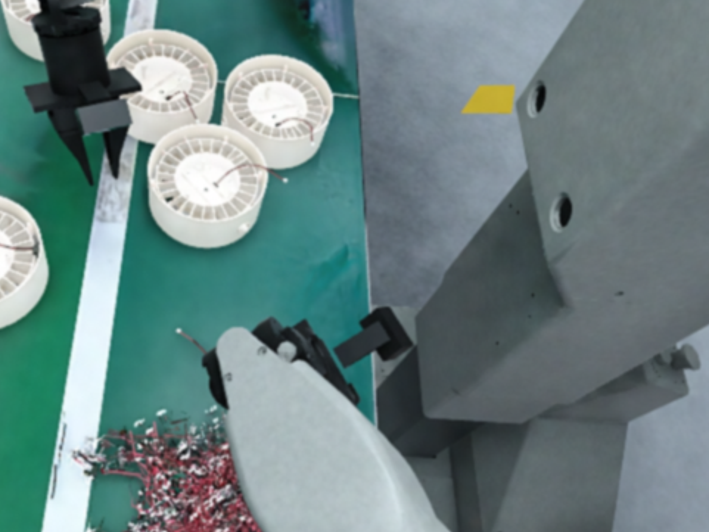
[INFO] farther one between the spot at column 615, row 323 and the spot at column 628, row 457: spot at column 628, row 457
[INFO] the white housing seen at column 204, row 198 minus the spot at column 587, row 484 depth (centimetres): -35
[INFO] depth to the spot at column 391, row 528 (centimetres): 38
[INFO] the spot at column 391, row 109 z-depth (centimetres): 204
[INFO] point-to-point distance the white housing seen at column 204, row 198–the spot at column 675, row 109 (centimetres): 53
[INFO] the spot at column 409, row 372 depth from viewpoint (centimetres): 113
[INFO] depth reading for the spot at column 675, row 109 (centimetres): 46
